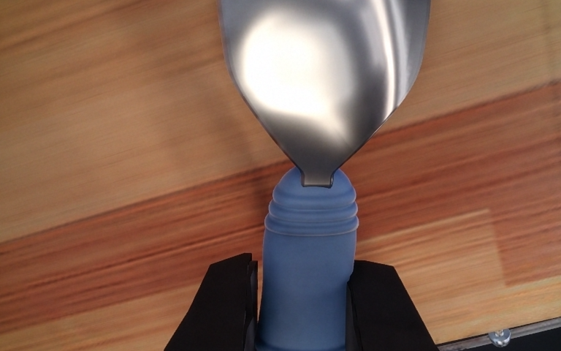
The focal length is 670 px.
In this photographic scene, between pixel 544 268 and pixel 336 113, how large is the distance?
0.099 m

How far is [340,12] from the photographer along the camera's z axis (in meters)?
0.097

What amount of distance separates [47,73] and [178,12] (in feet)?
0.107

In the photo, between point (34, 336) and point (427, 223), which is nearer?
point (427, 223)

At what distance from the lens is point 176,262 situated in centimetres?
17.5

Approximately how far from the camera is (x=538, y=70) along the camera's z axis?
143 mm

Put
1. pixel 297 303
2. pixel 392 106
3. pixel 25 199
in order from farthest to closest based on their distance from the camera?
pixel 25 199 > pixel 297 303 > pixel 392 106

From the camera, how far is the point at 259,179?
15.9cm

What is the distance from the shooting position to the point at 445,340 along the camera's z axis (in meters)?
0.193

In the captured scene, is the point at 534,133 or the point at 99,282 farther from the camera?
the point at 99,282

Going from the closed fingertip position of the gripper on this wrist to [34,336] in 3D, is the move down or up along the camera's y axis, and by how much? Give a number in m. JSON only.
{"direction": "down", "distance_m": 0.019}

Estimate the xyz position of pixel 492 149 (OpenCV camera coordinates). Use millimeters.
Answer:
(49, -6, 155)

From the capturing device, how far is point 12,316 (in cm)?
18.6

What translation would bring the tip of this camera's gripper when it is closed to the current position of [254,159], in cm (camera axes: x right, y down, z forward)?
(-1.1, -3.0, 0.5)

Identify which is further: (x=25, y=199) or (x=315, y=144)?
(x=25, y=199)

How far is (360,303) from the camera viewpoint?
5.28 inches

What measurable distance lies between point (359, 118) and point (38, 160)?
0.085 meters

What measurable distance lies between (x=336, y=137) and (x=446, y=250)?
0.251ft

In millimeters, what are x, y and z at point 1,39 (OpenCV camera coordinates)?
(-58, -28, 139)

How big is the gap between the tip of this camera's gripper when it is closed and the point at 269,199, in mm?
25

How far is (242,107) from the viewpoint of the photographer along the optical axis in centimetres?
14.8

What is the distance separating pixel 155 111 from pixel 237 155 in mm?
21

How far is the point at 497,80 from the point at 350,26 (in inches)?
2.33

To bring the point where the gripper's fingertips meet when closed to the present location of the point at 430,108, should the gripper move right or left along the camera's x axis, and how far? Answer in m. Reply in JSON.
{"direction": "right", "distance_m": 0.028}

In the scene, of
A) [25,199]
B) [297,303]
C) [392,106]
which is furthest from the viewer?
[25,199]

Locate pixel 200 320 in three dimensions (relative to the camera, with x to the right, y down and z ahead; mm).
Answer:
(-15, 27, 125)

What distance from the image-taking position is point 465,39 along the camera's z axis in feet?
0.456
